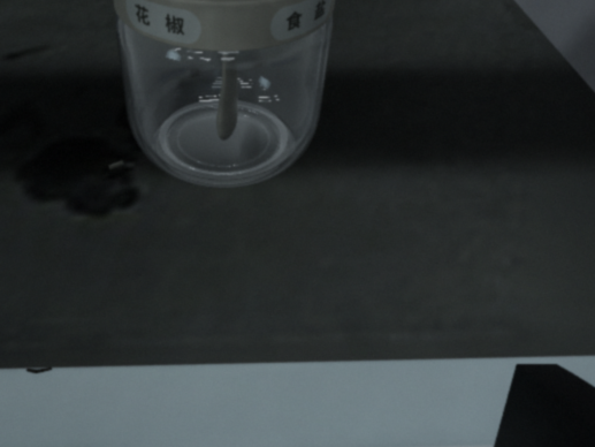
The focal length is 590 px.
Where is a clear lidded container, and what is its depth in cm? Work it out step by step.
Position in the image: (222, 112)
Edge pixels: (123, 84), (324, 84)
Apparent size = 324 − 123 = 201 px
True size ≈ 7.4 cm
Distance from the camera = focal length × true size ÷ apparent size = 590 × 7.4 ÷ 201 = 21.7 cm
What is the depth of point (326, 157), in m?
0.257
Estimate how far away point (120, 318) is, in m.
0.196
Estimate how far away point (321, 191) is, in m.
0.241
